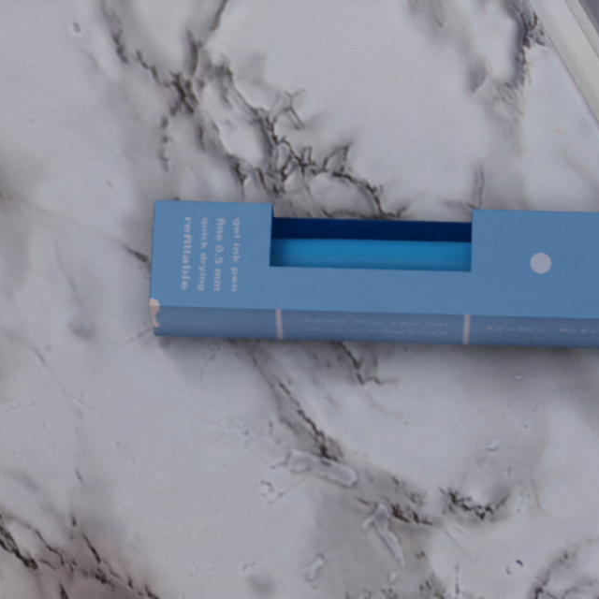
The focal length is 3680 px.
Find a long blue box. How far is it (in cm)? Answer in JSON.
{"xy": [211, 256], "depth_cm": 115.7}
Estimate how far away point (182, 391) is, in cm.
117.5
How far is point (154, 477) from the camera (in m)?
1.166
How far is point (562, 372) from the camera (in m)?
1.175
